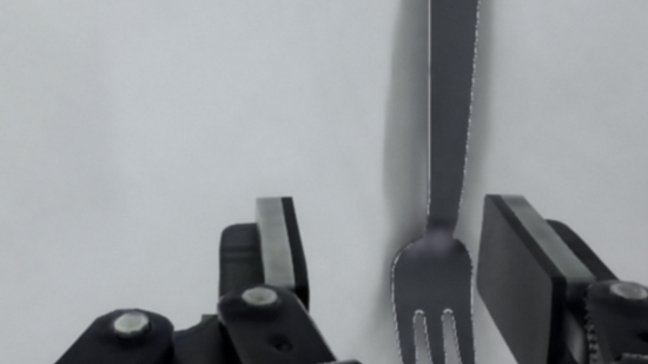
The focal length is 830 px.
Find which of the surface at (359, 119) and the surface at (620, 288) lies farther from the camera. the surface at (359, 119)
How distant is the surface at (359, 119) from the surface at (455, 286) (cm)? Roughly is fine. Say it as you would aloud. six centimetres
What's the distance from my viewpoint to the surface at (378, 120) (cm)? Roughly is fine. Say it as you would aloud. twenty-five centimetres
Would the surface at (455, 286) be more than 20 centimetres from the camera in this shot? yes
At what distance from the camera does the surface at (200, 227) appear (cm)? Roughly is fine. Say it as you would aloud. twenty-five centimetres
